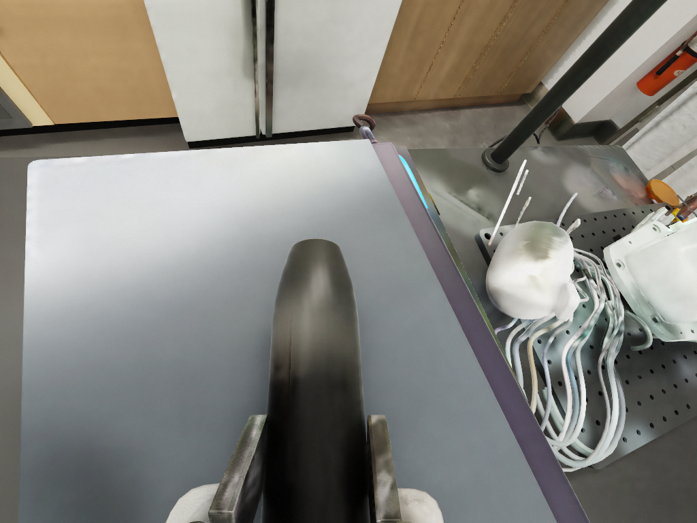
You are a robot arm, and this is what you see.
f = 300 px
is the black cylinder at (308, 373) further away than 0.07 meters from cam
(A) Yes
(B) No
A
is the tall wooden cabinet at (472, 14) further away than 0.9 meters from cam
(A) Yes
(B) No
A
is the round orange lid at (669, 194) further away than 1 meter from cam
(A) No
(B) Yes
A
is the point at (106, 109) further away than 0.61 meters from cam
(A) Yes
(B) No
A
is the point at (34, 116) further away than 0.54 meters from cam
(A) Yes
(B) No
A
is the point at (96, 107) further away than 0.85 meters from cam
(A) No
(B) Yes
B
